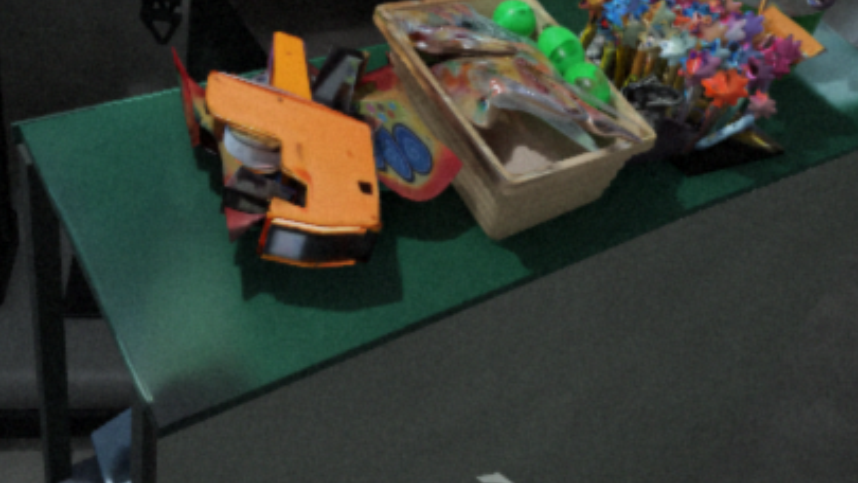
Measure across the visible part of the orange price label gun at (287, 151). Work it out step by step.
True size ≈ 11.4 cm
Opposite edges: (235, 159), (379, 139)
Size in the image = √((379 - 235)² + (159 - 139)²) = 145 px
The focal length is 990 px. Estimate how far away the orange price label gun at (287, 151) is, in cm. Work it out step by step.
Distance from the camera = focal length × true size / size in the image = 990 × 11.4 / 145 = 77.8 cm
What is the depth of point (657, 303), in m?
1.10
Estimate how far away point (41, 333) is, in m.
0.94
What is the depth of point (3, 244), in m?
1.64
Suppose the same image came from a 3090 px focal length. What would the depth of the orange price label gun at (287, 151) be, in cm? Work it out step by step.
Distance from the camera = focal length × true size / size in the image = 3090 × 11.4 / 145 = 242.9 cm
